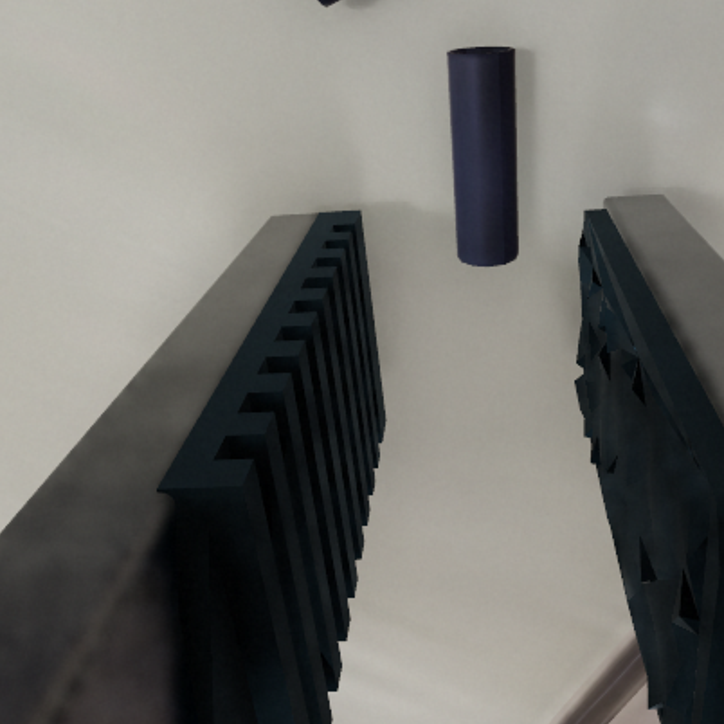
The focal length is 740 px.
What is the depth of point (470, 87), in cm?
6.6
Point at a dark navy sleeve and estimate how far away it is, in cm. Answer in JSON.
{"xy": [472, 99], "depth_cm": 6.6}
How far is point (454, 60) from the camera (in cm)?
6.6
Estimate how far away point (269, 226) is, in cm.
6.8
